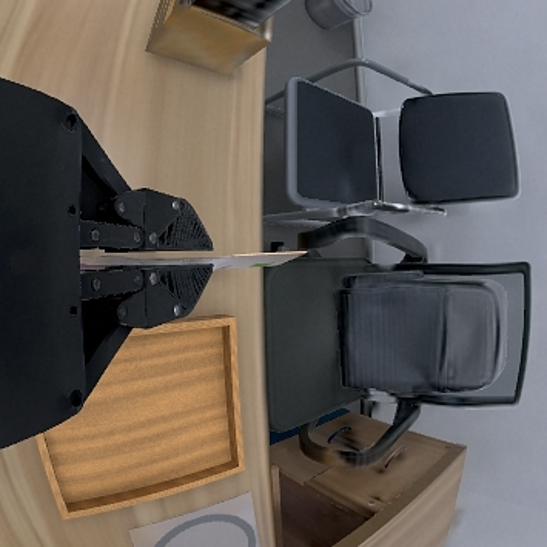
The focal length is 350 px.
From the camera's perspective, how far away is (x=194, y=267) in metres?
0.176

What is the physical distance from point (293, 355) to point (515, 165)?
0.904 metres

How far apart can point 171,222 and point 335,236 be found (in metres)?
0.625

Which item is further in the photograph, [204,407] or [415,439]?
[415,439]

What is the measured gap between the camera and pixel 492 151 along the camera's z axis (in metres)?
0.928

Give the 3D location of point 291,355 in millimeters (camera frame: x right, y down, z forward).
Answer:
(46, 212, 891)

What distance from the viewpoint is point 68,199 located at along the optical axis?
7.4 cm

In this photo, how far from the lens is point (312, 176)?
102.5 cm

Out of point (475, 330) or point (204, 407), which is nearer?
point (204, 407)

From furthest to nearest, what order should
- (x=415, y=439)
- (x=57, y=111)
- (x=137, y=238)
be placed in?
(x=415, y=439), (x=137, y=238), (x=57, y=111)

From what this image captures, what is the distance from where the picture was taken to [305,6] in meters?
1.395

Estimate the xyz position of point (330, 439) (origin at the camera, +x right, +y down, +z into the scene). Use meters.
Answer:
(0.177, 0.550, 1.055)

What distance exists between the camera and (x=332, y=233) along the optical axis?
75.0cm

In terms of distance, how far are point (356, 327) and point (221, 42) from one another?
0.793m

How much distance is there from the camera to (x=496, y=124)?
90.6 centimetres

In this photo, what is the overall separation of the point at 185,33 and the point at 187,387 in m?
0.362

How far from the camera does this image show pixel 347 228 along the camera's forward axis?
746 mm
